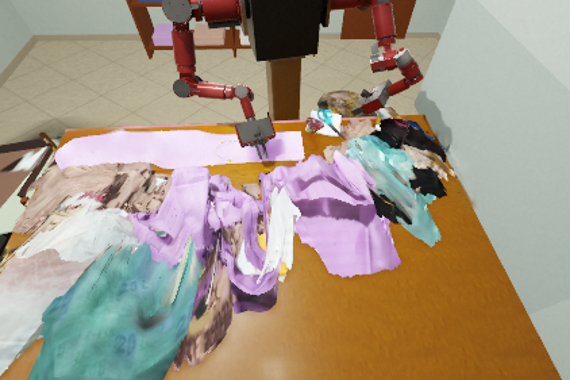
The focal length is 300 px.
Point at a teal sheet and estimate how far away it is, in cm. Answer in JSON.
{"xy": [88, 338], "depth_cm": 78.3}
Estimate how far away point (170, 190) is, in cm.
101.2
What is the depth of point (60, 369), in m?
0.738
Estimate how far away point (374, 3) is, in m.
1.285
